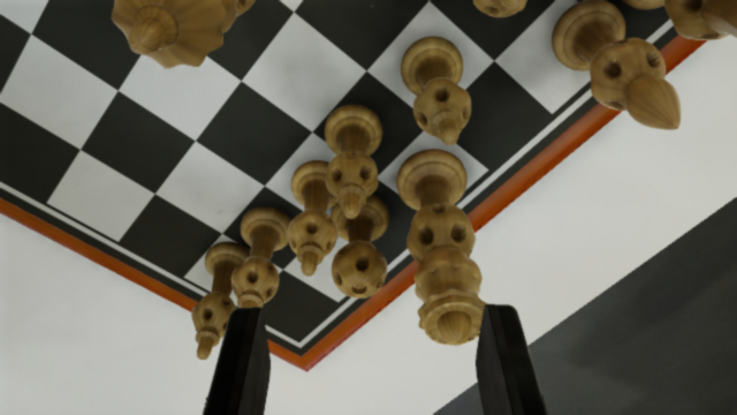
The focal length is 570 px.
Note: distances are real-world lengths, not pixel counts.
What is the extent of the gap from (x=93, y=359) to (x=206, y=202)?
0.169m

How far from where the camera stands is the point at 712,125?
28.3 cm

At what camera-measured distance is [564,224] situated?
318 mm

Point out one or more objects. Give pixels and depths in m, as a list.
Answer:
- tan pawn (439, 88): 0.208 m
- tan bishop (616, 82): 0.197 m

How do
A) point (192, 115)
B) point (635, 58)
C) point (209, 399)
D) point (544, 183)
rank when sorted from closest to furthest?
point (209, 399) < point (635, 58) < point (192, 115) < point (544, 183)

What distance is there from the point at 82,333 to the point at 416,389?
8.89 inches

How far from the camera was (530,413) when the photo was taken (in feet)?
0.317

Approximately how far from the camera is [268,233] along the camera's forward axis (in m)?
0.286

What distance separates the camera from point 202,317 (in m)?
0.268

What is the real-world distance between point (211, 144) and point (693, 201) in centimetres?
25.6

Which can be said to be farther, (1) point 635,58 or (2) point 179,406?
(2) point 179,406

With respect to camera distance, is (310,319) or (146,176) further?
(310,319)

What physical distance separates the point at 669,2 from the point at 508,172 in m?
0.110

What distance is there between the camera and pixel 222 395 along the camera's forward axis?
0.100 m

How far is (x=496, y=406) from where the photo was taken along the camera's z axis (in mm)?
109

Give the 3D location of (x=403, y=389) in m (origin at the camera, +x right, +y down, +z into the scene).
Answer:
(0.025, 0.128, 0.402)

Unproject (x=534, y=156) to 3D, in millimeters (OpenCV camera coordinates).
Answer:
(81, -25, 278)

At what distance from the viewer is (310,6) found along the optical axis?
0.772 feet
